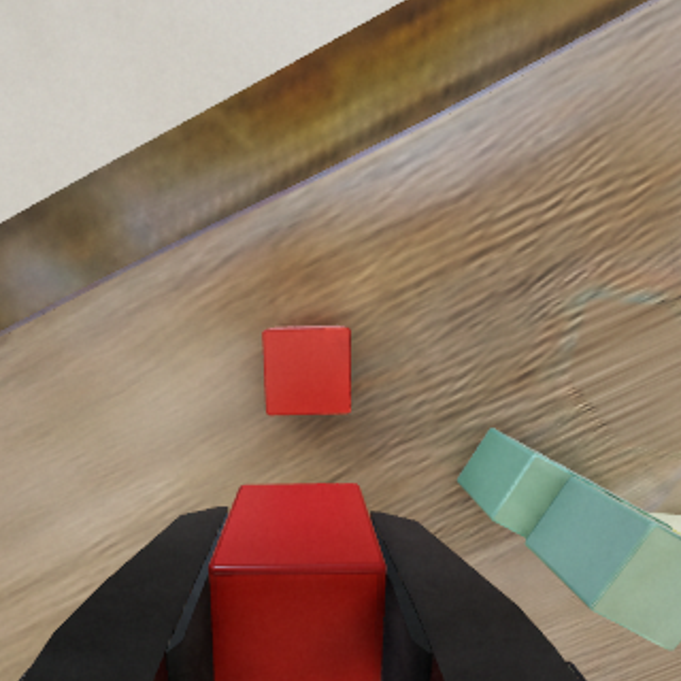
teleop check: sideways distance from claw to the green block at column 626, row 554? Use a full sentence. The left/right displacement of the green block at column 626, row 554 relative to the tool tip is 0.088 meters right.
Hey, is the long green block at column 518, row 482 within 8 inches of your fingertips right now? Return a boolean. true
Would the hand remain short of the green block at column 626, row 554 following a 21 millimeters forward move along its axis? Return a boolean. false
